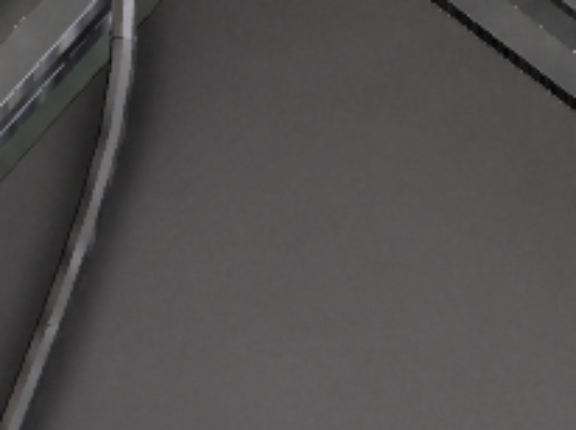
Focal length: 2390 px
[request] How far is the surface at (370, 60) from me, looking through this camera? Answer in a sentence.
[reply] I'd say 59.4 cm.
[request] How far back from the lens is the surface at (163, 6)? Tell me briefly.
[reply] Roughly 59.2 cm from the viewpoint.
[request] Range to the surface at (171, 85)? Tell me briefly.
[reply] Approximately 58.7 cm.
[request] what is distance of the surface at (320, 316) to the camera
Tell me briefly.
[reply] Depth: 57.4 cm.
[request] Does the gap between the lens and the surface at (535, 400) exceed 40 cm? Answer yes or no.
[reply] Yes
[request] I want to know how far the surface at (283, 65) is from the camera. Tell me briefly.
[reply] Roughly 59.1 cm.
